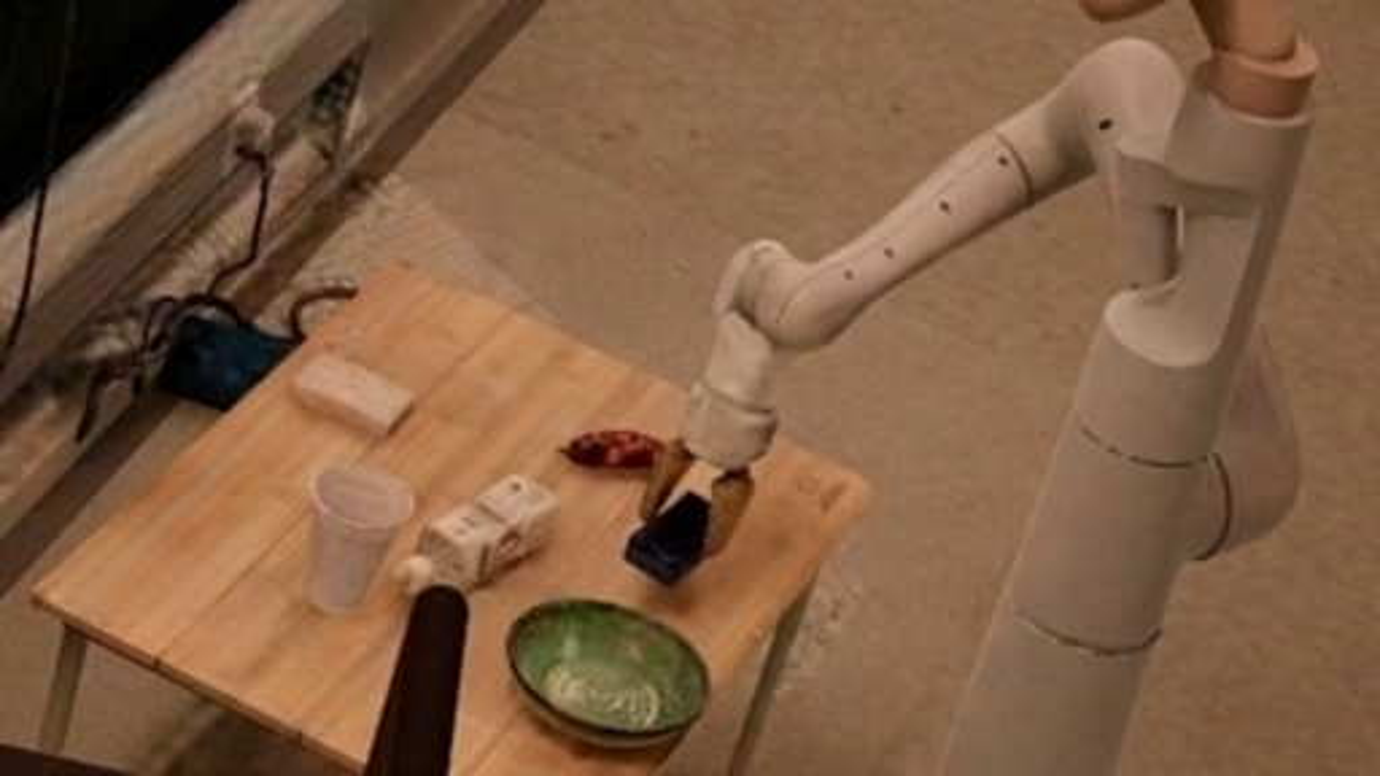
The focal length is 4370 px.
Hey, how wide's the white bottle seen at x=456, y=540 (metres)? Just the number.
0.07

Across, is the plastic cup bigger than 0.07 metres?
yes

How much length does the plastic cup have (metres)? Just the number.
0.14

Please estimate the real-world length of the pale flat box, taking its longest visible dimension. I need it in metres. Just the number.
0.12

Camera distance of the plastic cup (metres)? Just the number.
4.28

